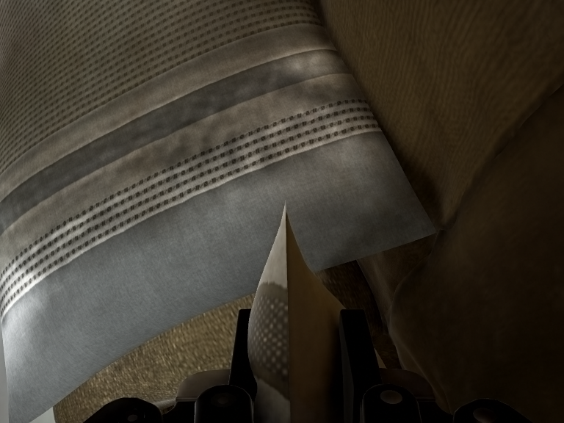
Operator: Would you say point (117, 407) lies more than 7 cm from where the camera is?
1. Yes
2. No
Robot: 1
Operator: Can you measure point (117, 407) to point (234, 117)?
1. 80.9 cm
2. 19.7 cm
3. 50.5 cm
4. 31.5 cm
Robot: 4
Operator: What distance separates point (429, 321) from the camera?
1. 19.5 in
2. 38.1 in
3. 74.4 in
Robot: 1
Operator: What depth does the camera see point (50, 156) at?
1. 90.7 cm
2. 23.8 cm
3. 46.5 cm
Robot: 3
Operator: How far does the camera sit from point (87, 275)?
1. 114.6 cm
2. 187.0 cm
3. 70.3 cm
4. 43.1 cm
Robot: 4
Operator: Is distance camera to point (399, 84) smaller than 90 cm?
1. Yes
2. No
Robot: 1
